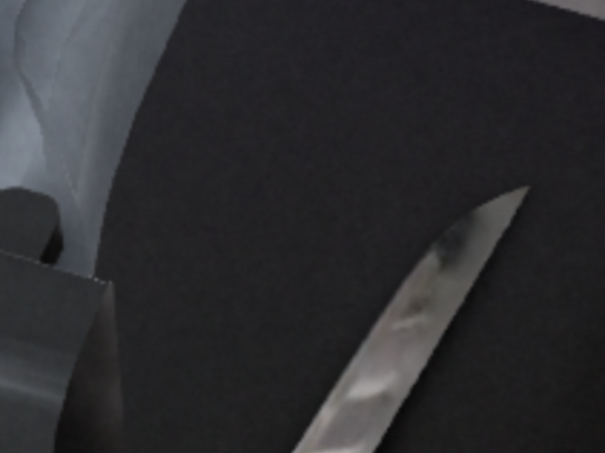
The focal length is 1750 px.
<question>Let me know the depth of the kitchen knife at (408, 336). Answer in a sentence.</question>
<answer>Seen from the camera, the kitchen knife at (408, 336) lies at a depth of 62.2 centimeters.</answer>
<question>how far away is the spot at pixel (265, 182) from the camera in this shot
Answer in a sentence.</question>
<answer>The spot at pixel (265, 182) has a depth from the camera of 64.7 centimeters.</answer>
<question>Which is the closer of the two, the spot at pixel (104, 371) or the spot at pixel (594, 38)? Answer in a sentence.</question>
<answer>Out of the spot at pixel (104, 371) and the spot at pixel (594, 38), closest to the camera is the spot at pixel (104, 371).</answer>
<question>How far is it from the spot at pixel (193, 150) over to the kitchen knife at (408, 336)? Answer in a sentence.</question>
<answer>The distance separating the spot at pixel (193, 150) and the kitchen knife at (408, 336) is roughly 10.7 centimeters.</answer>
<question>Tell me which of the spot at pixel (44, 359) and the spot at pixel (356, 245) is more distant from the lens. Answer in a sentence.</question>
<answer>Depth comparison of the spot at pixel (44, 359) and the spot at pixel (356, 245): the farther is the spot at pixel (356, 245).</answer>
